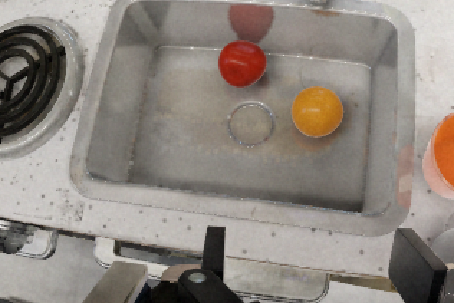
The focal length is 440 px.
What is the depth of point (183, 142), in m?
0.39
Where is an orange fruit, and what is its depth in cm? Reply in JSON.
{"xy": [308, 109], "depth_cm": 33.9}
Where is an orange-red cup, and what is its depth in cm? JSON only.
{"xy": [448, 167], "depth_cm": 28.7}
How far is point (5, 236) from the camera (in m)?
0.37
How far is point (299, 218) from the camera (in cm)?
29.6
